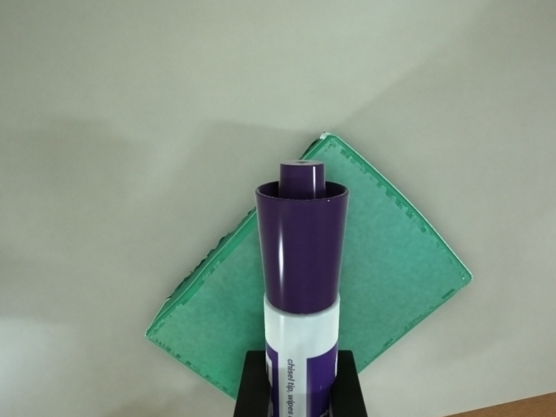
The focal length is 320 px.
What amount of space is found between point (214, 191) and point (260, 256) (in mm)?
30

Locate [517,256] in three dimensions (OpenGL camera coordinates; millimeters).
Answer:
(85, -17, -106)

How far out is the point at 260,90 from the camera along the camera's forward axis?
0.316ft

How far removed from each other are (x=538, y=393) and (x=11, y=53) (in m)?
0.221

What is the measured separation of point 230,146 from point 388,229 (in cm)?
5.4

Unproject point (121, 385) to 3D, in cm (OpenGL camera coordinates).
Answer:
(-6.3, -7.1, -13.2)

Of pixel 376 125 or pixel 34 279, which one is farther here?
pixel 34 279

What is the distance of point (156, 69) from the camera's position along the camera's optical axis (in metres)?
0.096

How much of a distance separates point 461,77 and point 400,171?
3.2cm

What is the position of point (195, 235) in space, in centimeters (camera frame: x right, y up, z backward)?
(-2.8, -0.9, -11.1)

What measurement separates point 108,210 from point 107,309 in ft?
0.127

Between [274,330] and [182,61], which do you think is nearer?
[274,330]

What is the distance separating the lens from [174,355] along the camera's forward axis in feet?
0.333

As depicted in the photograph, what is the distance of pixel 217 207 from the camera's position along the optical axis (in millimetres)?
108

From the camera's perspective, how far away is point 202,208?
4.26 inches

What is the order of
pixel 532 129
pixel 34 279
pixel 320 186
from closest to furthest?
1. pixel 320 186
2. pixel 532 129
3. pixel 34 279

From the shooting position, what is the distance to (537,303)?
11.1 centimetres

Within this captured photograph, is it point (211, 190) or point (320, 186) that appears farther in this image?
point (211, 190)

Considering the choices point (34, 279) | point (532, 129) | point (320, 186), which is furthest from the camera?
point (34, 279)

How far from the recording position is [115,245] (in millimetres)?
114

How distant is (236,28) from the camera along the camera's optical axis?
0.301ft

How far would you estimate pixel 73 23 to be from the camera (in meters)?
0.094
